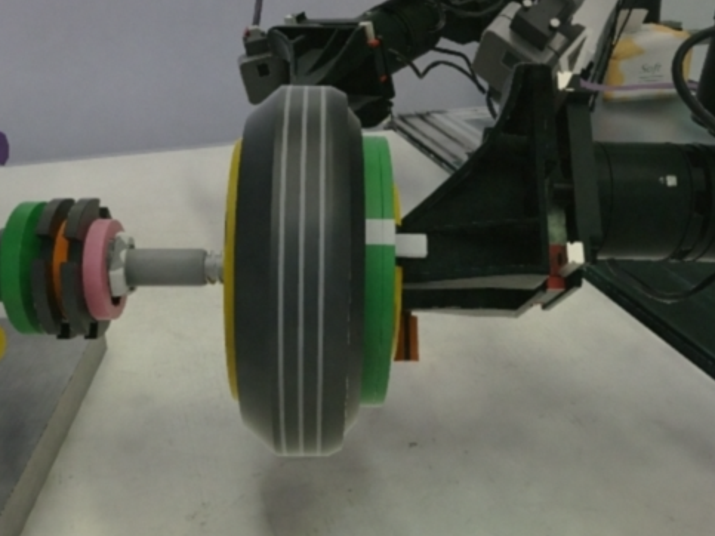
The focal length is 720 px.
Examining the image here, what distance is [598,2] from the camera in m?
0.678

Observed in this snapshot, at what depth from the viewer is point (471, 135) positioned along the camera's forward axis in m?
0.947

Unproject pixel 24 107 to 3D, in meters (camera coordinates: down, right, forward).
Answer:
(-0.196, -0.406, 0.866)

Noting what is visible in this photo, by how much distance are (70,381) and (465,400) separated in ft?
0.811

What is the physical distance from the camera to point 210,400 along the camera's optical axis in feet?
1.512

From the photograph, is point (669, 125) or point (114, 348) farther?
point (669, 125)

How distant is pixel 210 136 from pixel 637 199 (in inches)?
28.92

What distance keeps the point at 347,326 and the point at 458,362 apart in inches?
10.39

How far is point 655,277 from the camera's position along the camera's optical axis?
62.0 centimetres

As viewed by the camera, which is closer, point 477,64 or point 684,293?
point 684,293

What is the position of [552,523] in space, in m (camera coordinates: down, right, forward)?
(0.135, 0.103, 0.379)

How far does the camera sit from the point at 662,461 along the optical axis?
1.384 feet

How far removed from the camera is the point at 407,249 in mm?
288

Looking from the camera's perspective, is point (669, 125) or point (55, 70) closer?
point (55, 70)

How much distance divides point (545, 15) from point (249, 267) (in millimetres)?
209

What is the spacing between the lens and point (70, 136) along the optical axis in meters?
0.901

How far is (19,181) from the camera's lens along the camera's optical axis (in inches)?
30.73
